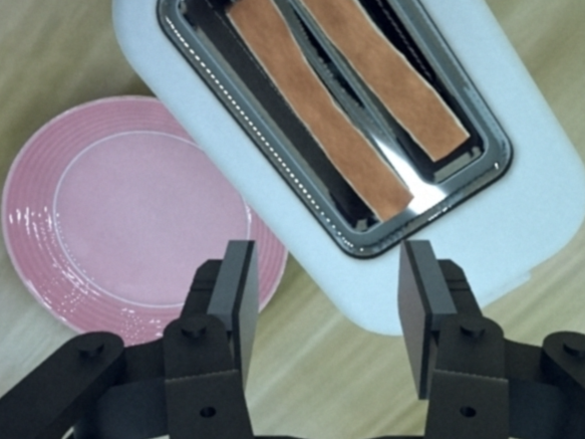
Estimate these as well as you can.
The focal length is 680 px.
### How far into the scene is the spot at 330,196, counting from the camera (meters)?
0.317 m.

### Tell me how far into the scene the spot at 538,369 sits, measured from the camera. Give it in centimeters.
12.8 cm.

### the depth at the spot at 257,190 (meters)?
0.303 m.

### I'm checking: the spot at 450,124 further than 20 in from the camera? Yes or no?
No.

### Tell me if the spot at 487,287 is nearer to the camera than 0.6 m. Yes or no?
Yes.

